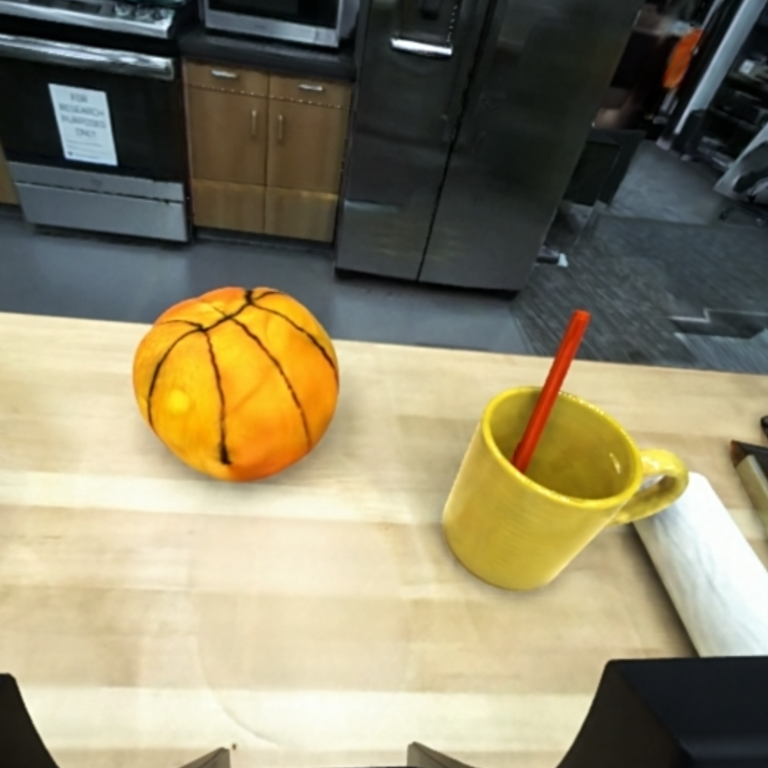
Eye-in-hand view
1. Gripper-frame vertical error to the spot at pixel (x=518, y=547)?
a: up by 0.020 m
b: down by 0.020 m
b
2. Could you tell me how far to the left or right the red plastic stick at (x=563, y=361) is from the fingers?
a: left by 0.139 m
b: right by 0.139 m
b
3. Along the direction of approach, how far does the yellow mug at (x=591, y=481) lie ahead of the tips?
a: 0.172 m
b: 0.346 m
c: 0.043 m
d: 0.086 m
a
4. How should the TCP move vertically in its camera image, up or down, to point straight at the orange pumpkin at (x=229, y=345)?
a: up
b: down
a
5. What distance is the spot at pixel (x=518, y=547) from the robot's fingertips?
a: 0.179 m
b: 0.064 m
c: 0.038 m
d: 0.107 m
a
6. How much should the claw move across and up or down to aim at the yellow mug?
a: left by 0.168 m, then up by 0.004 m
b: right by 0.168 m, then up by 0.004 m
b
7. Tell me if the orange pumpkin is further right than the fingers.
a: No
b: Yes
a
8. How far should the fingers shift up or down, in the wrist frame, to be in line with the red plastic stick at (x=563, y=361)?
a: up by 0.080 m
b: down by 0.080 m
a
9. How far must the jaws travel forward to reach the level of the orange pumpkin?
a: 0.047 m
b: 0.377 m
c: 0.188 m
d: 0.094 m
c
